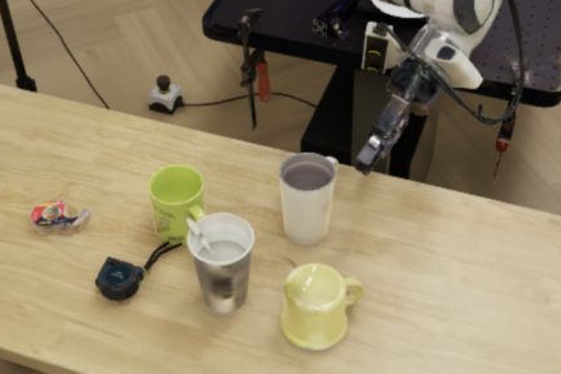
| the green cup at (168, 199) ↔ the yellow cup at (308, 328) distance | 0.3 meters |
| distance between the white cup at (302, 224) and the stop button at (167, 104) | 1.3 meters |
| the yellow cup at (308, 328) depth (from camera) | 1.2 meters |
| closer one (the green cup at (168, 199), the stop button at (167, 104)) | the green cup |
